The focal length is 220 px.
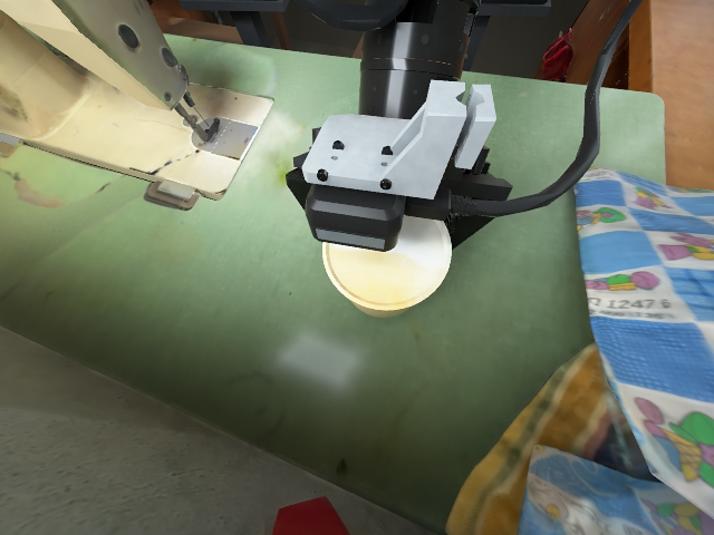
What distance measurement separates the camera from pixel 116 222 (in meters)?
0.290

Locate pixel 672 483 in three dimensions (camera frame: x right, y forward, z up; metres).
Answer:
(0.129, 0.090, -0.089)

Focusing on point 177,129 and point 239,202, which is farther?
point 177,129

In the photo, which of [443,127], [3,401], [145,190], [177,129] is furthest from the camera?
[177,129]

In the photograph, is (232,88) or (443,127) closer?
(443,127)

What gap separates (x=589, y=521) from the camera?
0.109 metres

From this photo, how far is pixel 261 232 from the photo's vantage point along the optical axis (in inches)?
10.50

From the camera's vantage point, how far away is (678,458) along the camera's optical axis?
0.305ft

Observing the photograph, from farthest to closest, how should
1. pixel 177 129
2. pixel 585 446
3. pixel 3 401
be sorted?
1. pixel 177 129
2. pixel 3 401
3. pixel 585 446

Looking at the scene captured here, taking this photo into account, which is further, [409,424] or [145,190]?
[145,190]

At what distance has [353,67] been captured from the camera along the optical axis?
33.3 centimetres

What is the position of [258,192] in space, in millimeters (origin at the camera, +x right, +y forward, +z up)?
(-127, 284, 97)

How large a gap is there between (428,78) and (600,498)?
0.230 meters

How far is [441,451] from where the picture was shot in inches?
7.44

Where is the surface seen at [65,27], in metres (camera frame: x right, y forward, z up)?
(-0.227, 0.171, 0.187)

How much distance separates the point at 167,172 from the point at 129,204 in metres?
0.065

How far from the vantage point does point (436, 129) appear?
61mm

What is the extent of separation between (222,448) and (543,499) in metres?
0.226

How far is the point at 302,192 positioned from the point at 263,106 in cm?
28.0

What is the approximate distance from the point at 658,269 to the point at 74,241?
583mm

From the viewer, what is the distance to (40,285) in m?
0.273

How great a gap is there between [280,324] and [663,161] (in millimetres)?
458

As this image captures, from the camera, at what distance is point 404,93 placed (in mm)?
113
